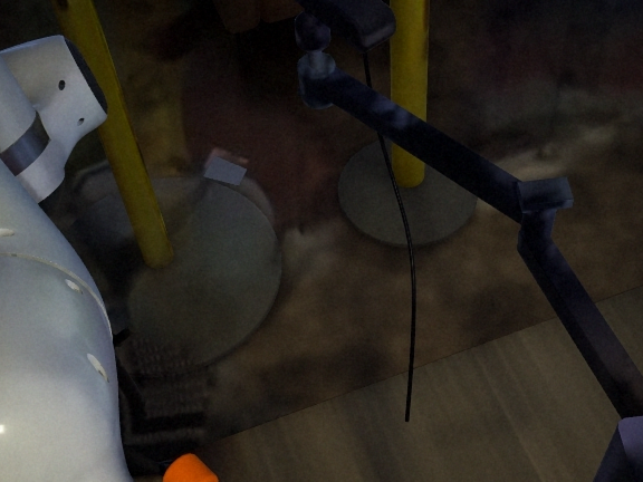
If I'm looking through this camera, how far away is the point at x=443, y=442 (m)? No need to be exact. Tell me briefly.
I'd estimate 2.0 m.
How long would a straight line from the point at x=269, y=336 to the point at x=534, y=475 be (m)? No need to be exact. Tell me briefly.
It comes to 0.7 m.
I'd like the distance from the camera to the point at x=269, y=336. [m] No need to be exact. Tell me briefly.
Approximately 2.2 m.
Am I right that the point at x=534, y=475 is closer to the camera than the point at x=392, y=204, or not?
Yes.
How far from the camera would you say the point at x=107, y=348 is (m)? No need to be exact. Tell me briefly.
Maybe 0.4 m.
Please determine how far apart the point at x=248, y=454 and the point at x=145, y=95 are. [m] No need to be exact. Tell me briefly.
About 1.1 m.
